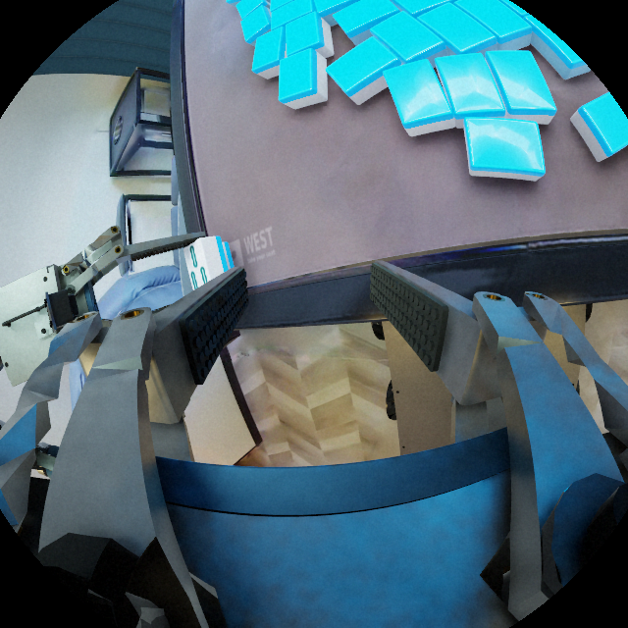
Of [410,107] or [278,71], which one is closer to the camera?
[410,107]

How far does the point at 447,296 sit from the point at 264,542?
0.07m

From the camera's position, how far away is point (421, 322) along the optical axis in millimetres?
72

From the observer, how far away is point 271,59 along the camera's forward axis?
0.15 metres

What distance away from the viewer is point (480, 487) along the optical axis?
0.01 m

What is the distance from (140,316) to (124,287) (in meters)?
0.90

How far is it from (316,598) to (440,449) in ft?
0.06

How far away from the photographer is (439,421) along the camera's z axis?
0.65m

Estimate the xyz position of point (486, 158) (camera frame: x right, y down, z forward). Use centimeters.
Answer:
(10.3, -9.3, 10.8)

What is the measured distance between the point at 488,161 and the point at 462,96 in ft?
0.15

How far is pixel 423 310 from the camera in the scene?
0.07 m

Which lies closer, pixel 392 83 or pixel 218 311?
pixel 218 311

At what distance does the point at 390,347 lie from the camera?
2.209ft

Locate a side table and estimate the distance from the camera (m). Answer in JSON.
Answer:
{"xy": [126, 111], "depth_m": 0.747}

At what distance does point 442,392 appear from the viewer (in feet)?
2.04

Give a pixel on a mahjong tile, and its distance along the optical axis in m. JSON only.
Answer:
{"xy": [521, 142], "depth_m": 0.091}

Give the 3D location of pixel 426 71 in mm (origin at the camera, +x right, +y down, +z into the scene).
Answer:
(75, -161, 102)

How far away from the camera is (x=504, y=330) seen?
33mm

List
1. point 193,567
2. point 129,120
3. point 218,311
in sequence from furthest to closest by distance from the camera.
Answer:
1. point 129,120
2. point 218,311
3. point 193,567
